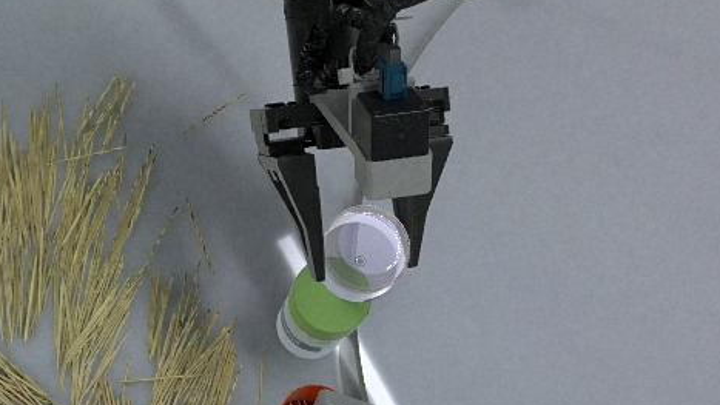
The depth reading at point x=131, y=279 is 30.9 in.
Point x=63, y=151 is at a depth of 31.7 in.
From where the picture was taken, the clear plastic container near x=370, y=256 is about 25.6 in away.
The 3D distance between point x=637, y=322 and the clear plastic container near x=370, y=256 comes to 10.3 in.
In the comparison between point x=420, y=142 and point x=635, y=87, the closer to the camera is point x=420, y=142.
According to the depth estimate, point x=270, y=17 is 34.6 in from the camera.
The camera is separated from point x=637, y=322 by 32.5 in.
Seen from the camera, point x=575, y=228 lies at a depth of 33.1 in.
